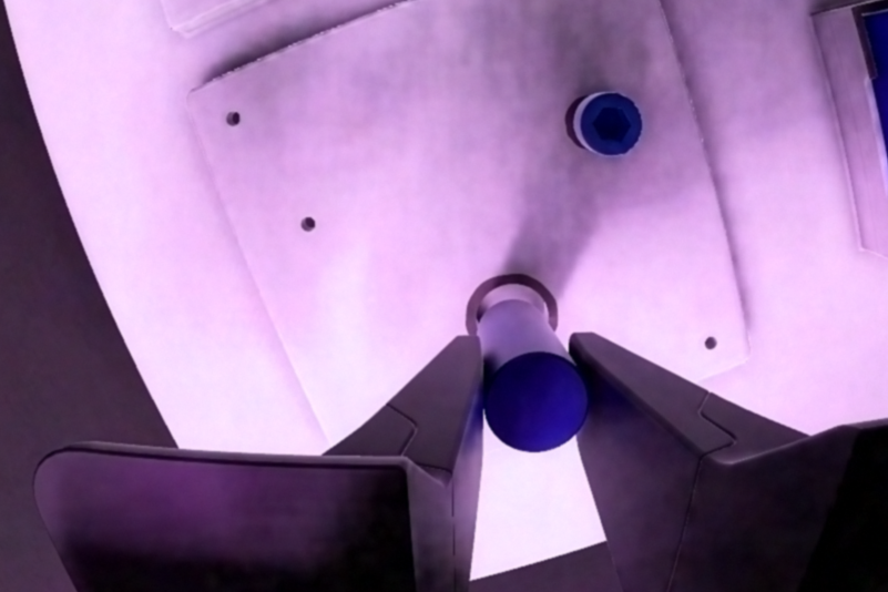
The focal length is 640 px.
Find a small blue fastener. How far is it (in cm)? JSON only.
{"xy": [596, 114], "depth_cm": 12.0}
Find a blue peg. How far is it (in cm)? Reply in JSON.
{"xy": [538, 369], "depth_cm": 9.2}
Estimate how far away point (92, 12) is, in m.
0.14
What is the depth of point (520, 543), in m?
0.17
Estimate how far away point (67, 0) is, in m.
0.14
